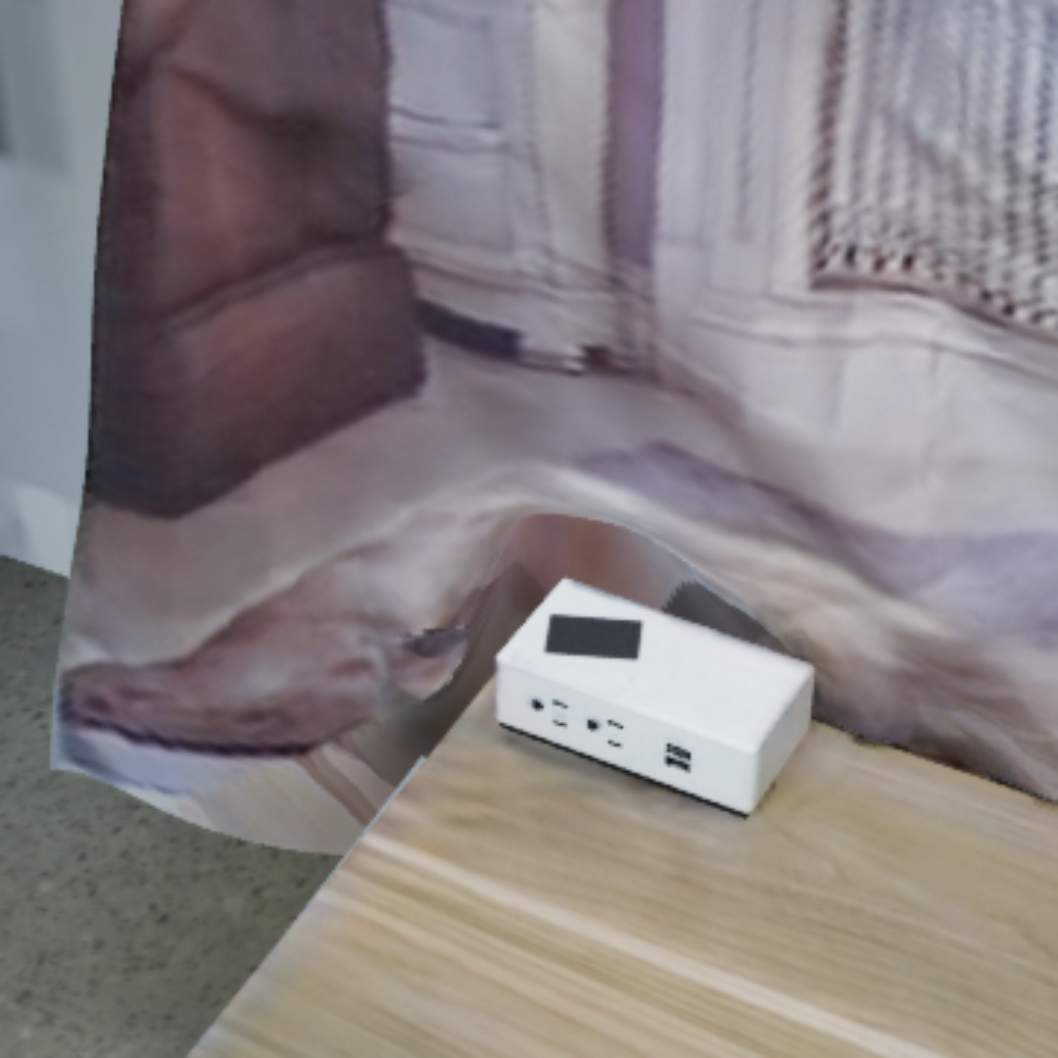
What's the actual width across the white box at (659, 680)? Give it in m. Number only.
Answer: 0.08
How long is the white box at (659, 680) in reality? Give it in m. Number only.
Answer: 0.15
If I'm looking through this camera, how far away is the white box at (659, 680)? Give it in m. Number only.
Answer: 1.27
